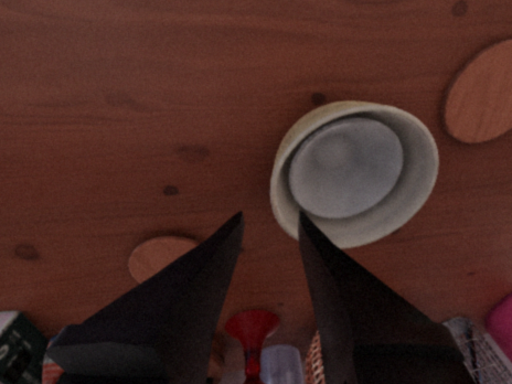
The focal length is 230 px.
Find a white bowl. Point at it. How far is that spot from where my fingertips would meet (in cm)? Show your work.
Where the fingertips would meet: pixel (270, 216), depth ≈ 13.4 cm
White bowl: pixel (364, 164), depth ≈ 20.1 cm
Forward = object depth - fingertip depth = 20.1 - 13.4 = 6.7 cm
Right of the fingertips ≈ 7.9 cm
Down from the fingertips ≈ -2.8 cm
Total distance = √(forward² + right² + down²) = √(6.7² + 7.9² + (-2.8)²) = 10.7 cm
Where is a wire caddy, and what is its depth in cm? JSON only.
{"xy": [454, 323], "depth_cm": 40.5}
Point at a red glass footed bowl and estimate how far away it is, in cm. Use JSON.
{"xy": [246, 331], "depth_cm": 31.3}
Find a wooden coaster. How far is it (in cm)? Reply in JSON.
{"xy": [480, 86], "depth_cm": 19.1}
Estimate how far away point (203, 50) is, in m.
0.161
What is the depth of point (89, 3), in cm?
14.2
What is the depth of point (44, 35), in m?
0.147
